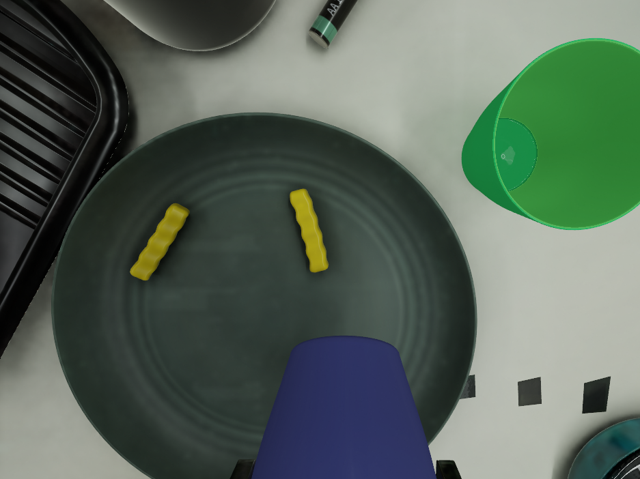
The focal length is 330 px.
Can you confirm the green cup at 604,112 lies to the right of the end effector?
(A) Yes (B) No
A
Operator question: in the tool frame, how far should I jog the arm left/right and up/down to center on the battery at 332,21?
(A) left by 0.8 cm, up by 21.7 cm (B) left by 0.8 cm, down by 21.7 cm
A
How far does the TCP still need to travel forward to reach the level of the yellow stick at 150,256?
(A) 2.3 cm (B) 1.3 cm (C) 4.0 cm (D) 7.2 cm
D
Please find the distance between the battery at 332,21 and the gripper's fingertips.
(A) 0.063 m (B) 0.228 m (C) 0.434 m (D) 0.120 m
B
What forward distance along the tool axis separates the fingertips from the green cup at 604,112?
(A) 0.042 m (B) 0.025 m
A
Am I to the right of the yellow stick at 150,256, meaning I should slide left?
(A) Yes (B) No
A
